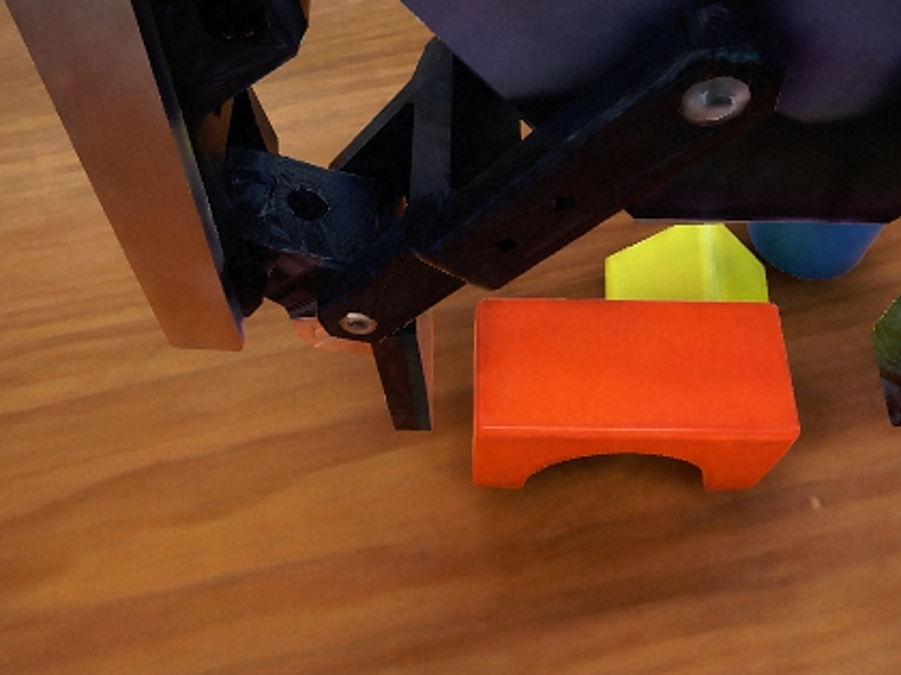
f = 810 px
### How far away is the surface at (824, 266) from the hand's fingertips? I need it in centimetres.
Right now, the surface at (824, 266) is 6.4cm from the gripper tips.

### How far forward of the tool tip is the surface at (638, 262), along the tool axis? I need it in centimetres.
The forward offset of the surface at (638, 262) from the gripper's fingertips along the gripper's axis is 0.6cm.

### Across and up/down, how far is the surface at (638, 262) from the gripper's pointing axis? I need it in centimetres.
Aligning the claw with the surface at (638, 262) in gripper coordinates takes 0.3cm to the right and 4.2cm up.

